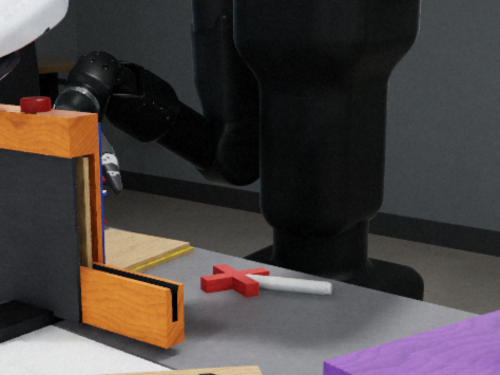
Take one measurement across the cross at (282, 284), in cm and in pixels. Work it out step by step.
Physical span ~ 11.6 cm
Endpoints: (200, 277), (332, 289)
Span in pixels = sqrt((332 - 200)**2 + (289 - 277)**2) = 133 px
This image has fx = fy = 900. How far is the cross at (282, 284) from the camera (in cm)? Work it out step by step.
Depth = focal length * physical span / span in pixels = 900 * 11.6 / 133 = 78.5 cm
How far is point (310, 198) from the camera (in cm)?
109.1
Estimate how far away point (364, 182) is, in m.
1.119
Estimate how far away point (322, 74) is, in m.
1.028
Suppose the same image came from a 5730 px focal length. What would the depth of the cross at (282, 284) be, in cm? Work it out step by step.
Depth = focal length * physical span / span in pixels = 5730 * 11.6 / 133 = 499.8 cm
